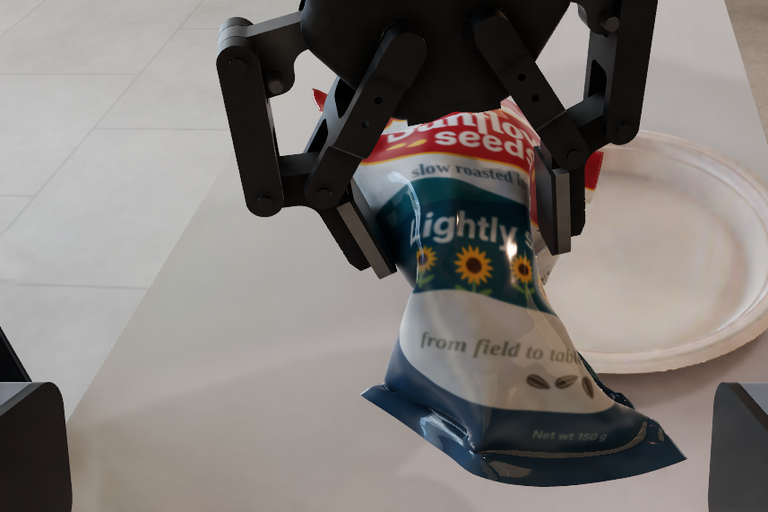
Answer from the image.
side-to-side offset of the point at 627,297 from fingertips right 0.104 m
Please say distance from gripper finger tip until the point at 375,119. approximately 0.152 m
How far forward of the tool tip is the point at 627,297, along the tool axis? approximately 0.337 m
Say how far the tool tip is from the point at 410,209. approximately 0.178 m
